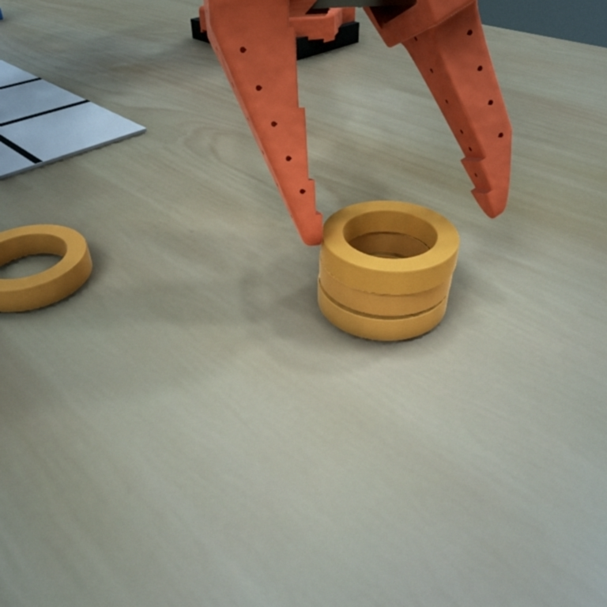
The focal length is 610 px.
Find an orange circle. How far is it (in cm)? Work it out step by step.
Location: (349, 260)
Edges: (320, 247), (459, 247)
Apparent size = 459 − 320 = 139 px
Real size ≈ 4.1 cm
Distance from the camera = focal length × real size ÷ apparent size = 610 × 4.1 ÷ 139 = 18.0 cm
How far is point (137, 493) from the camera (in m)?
0.14
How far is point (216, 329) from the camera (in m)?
0.19
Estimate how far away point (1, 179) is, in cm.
27.7
